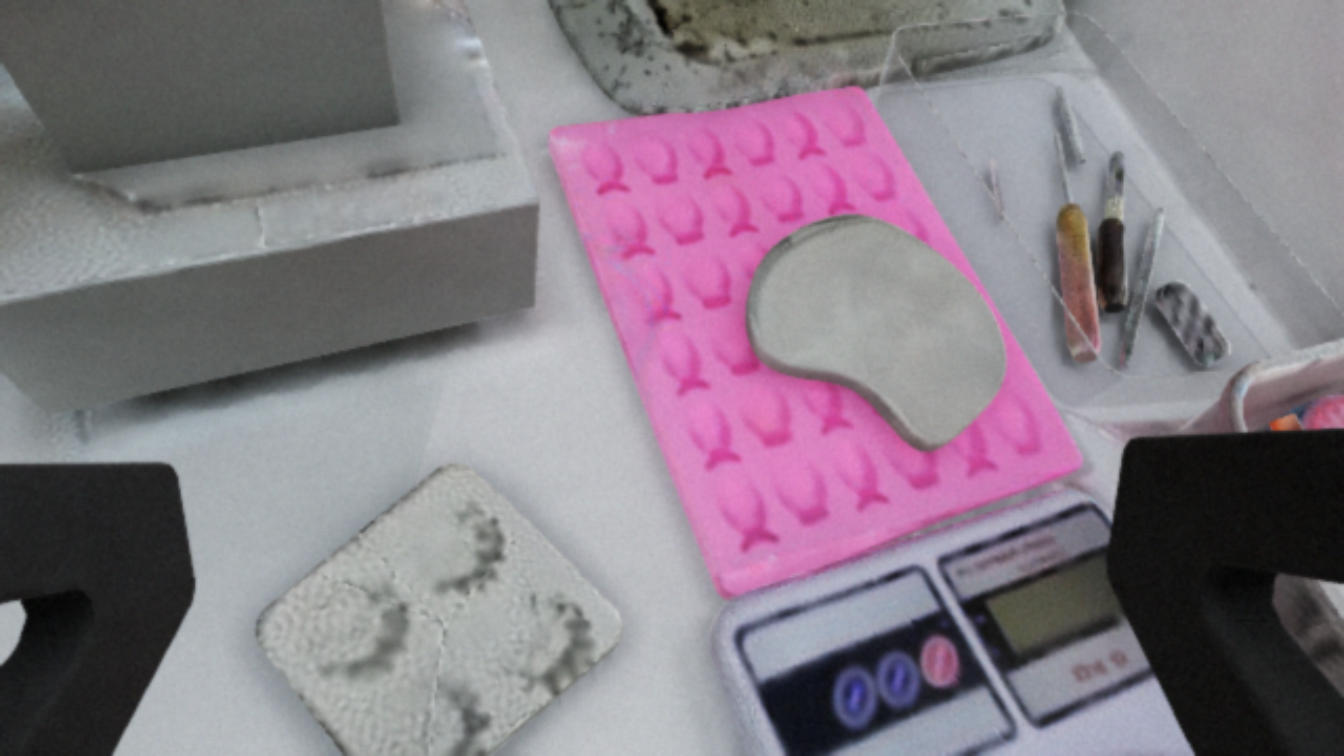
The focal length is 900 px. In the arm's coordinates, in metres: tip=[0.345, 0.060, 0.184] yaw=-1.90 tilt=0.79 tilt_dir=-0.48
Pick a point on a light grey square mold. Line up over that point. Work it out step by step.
Light grey square mold: at (379, 660)
Spot straight below the gripper: (557, 743)
Gap right in the image ≈ -0.051 m
Gap up in the image ≈ 0.020 m
Image right, in the arm's axes = (cos(yaw), sin(yaw)) = (cos(-1.90), sin(-1.90)) = (-0.323, -0.946)
Image up, in the arm's axes = (-sin(yaw), cos(yaw)) = (0.946, -0.323)
Move = gap right · image right + gap up · image up = -0.051 · (-0.323, -0.946) + 0.020 · (0.946, -0.323) = (0.035, 0.042) m
Goal = tip + move = (0.345, 0.060) + (0.035, 0.042) = (0.380, 0.102) m
Distance to move = √(0.035² + 0.042²) = 0.055 m
Lined up before moving (within 0.02 m)? 0.055 ≥ 0.02, so no
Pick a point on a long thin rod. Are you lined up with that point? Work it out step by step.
Long thin rod: at (1132, 320)
Spot straight below the gripper: (557, 743)
Gap right in the image ≈ 0.214 m
Gap up in the image ≈ 0.157 m
Image right, in the arm's axes = (cos(yaw), sin(yaw)) = (cos(-1.90), sin(-1.90)) = (-0.323, -0.946)
Image up, in the arm's axes = (-sin(yaw), cos(yaw)) = (0.946, -0.323)
Move = gap right · image right + gap up · image up = 0.214 · (-0.323, -0.946) + 0.157 · (0.946, -0.323) = (0.079, -0.253) m
Goal = tip + move = (0.345, 0.060) + (0.079, -0.253) = (0.424, -0.193) m
Distance to move = √(0.079² + (-0.253)²) = 0.265 m
Lined up (within 0.02 m)? 0.265 ≥ 0.02, so no
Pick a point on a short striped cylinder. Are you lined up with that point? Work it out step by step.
Short striped cylinder: at (1181, 318)
Spot straight below the gripper: (557, 743)
Gap right in the image ≈ 0.231 m
Gap up in the image ≈ 0.157 m
Image right, in the arm's axes = (cos(yaw), sin(yaw)) = (cos(-1.90), sin(-1.90)) = (-0.323, -0.946)
Image up, in the arm's axes = (-sin(yaw), cos(yaw)) = (0.946, -0.323)
Move = gap right · image right + gap up · image up = 0.231 · (-0.323, -0.946) + 0.157 · (0.946, -0.323) = (0.074, -0.269) m
Goal = tip + move = (0.345, 0.060) + (0.074, -0.269) = (0.419, -0.209) m
Distance to move = √(0.074² + (-0.269)²) = 0.279 m
Lined up (within 0.02 m)? 0.279 ≥ 0.02, so no
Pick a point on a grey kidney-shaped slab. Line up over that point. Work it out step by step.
Grey kidney-shaped slab: at (943, 358)
Spot straight below the gripper: (557, 743)
Gap right in the image ≈ 0.127 m
Gap up in the image ≈ 0.128 m
Image right, in the arm's axes = (cos(yaw), sin(yaw)) = (cos(-1.90), sin(-1.90)) = (-0.323, -0.946)
Image up, in the arm's axes = (-sin(yaw), cos(yaw)) = (0.946, -0.323)
Move = gap right · image right + gap up · image up = 0.127 · (-0.323, -0.946) + 0.128 · (0.946, -0.323) = (0.080, -0.161) m
Goal = tip + move = (0.345, 0.060) + (0.080, -0.161) = (0.425, -0.101) m
Distance to move = √(0.080² + (-0.161)²) = 0.180 m
Lined up before moving (within 0.02 m)? 0.180 ≥ 0.02, so no
